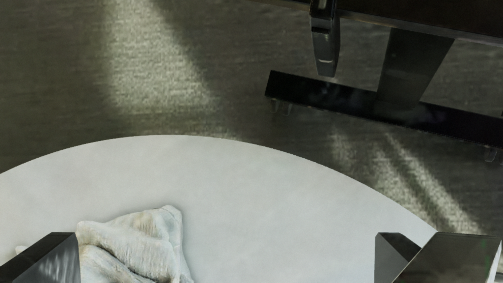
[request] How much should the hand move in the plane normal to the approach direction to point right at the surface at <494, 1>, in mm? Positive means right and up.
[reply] 214, 130
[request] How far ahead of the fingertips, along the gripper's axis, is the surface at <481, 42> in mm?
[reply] 350
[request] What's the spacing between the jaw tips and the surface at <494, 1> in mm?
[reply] 417
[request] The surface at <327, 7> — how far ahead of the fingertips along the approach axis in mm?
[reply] 308
